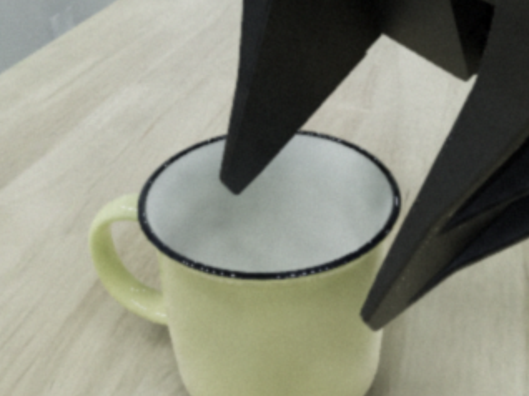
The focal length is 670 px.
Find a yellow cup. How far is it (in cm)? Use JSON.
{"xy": [248, 287], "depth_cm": 21.3}
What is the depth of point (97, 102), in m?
0.523
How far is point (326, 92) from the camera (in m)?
0.238
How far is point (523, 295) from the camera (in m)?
0.315
